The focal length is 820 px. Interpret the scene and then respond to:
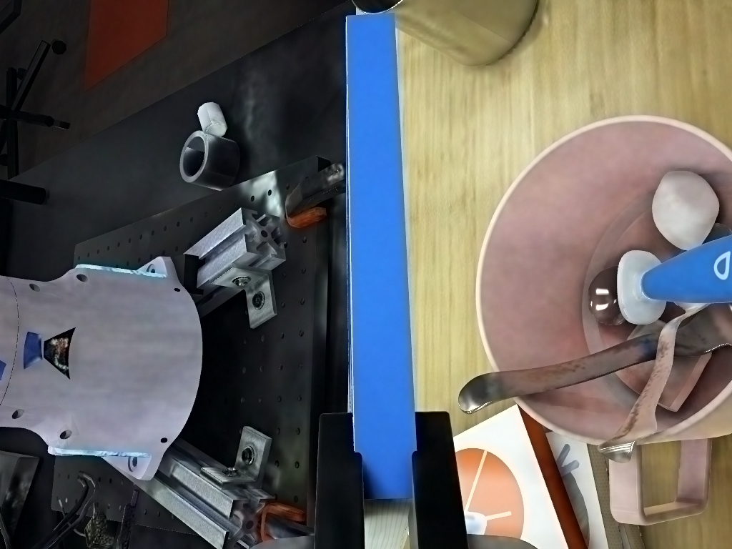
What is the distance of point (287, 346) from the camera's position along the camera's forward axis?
64.8 cm

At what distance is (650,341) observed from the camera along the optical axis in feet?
1.116

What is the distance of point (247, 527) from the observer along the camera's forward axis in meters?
0.617

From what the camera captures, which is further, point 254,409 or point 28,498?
point 28,498

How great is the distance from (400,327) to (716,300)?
19.9 centimetres

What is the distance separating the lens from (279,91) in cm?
74.6

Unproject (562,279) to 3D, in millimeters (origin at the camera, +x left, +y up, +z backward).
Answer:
(-94, -2, -391)

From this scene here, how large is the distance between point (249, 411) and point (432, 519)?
0.567m

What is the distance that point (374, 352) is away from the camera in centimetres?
14.0

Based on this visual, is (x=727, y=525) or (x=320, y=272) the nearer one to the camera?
(x=727, y=525)

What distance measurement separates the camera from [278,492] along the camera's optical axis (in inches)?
24.76

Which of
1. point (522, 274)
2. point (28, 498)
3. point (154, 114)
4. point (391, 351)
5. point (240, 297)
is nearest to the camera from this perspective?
point (391, 351)

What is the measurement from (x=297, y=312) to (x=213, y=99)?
297 millimetres

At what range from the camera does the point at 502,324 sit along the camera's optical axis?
14.17 inches

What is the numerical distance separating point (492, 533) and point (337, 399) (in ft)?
0.817

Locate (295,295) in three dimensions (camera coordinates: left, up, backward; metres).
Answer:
(0.056, -0.017, -0.651)

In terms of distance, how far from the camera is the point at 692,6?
15.60 inches
